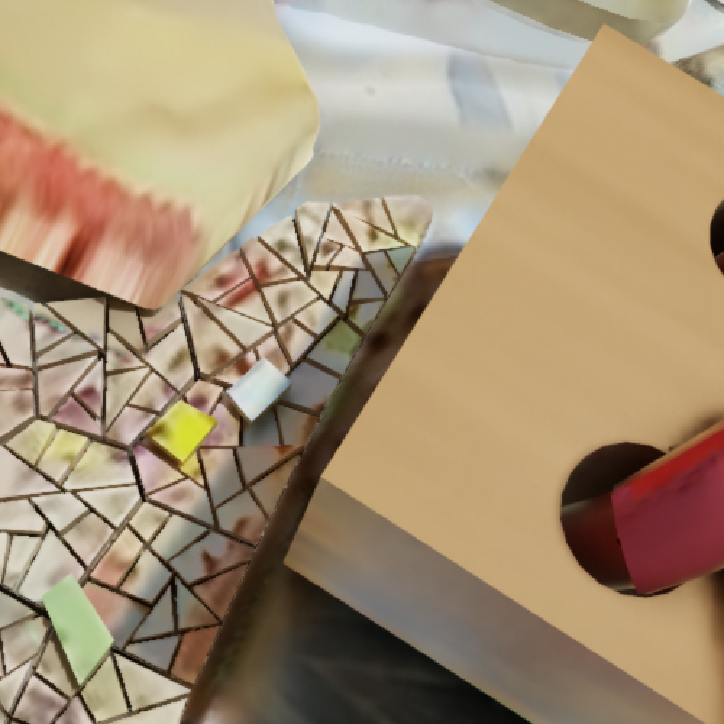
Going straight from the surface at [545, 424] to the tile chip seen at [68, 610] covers 4 inches.
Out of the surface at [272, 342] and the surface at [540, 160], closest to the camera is the surface at [540, 160].
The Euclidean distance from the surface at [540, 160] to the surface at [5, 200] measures 4 inches.
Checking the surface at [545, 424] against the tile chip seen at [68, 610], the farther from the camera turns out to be the tile chip seen at [68, 610].
